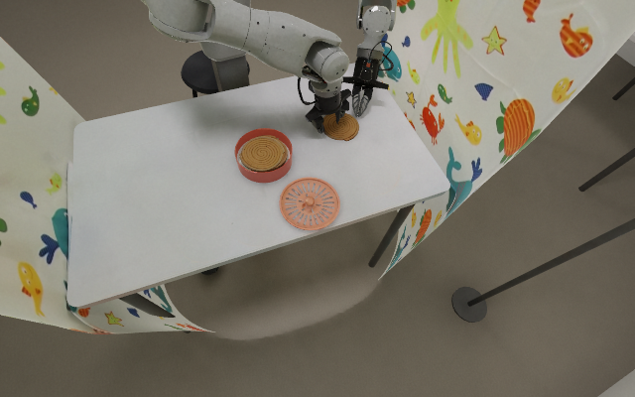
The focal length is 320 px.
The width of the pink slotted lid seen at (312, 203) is 16.3 centimetres.
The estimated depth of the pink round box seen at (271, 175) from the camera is 86.4 centimetres.
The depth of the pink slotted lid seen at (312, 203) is 84.4 centimetres.
